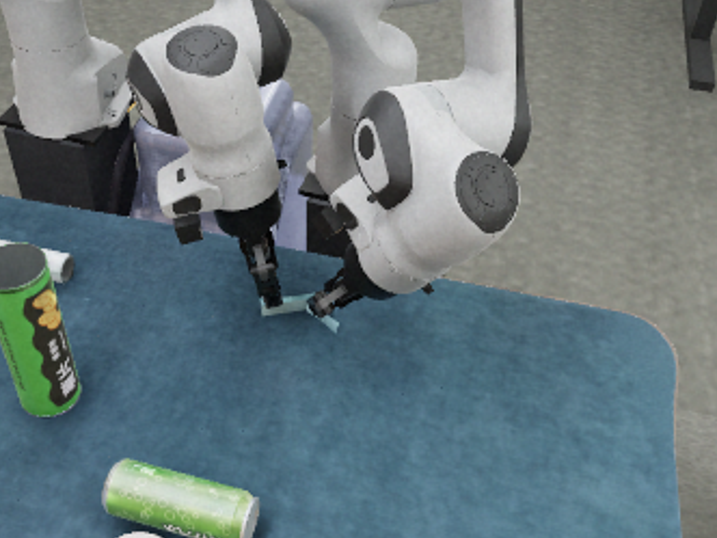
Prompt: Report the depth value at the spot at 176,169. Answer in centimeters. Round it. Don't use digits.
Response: ninety-five centimetres

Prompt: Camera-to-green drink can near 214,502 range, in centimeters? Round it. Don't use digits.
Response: eighty-five centimetres

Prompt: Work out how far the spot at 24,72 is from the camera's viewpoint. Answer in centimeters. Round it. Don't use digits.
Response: one hundred twenty-nine centimetres

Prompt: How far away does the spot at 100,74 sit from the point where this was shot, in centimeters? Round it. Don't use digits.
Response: one hundred thirty-four centimetres

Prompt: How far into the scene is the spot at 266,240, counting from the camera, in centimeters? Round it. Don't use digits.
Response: one hundred one centimetres

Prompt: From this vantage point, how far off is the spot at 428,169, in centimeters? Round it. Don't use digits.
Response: seventy-nine centimetres

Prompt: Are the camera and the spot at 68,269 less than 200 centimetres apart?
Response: yes

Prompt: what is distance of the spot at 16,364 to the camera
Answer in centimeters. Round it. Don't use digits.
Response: ninety-two centimetres

